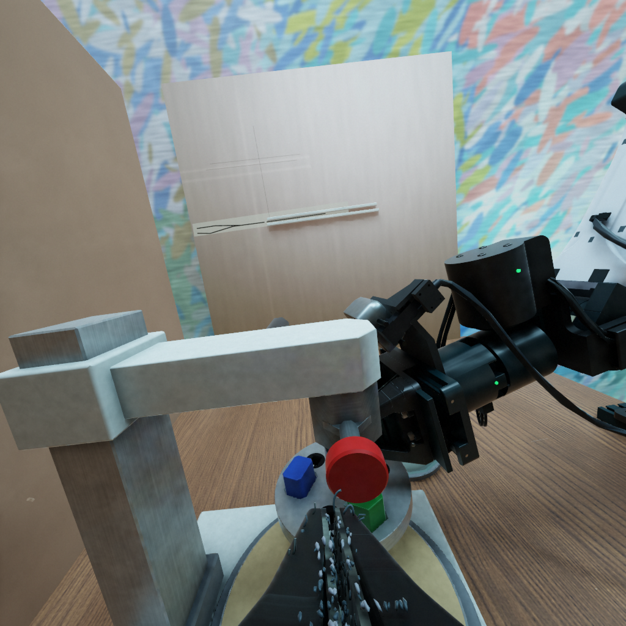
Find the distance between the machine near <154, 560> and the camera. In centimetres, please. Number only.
15.9

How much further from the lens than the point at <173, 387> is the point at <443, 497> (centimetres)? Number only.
18.2

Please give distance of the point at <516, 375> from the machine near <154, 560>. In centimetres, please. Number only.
28.2

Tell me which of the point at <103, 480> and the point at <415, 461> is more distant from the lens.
point at <415, 461>

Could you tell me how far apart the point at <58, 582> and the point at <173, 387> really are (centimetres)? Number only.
35.2

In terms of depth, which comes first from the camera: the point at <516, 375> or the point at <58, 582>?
point at <516, 375>

